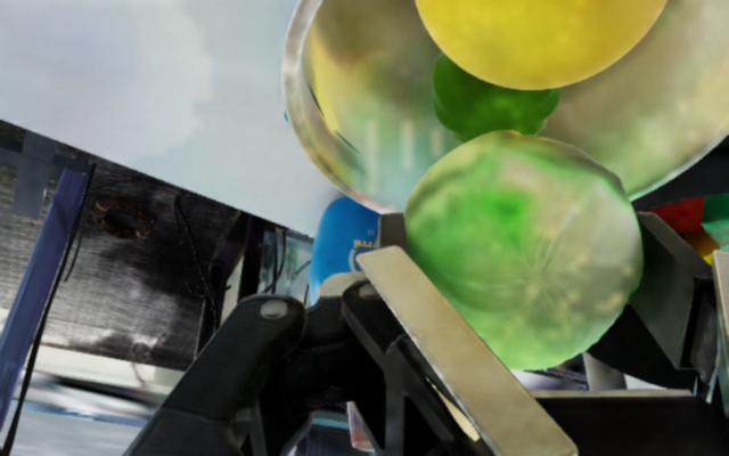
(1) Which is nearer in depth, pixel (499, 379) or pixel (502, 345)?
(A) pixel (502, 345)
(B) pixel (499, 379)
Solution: (B)
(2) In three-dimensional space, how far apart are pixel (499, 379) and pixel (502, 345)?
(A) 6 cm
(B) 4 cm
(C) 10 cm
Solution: (A)
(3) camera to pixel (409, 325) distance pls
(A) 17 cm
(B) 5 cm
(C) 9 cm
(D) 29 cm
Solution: (C)
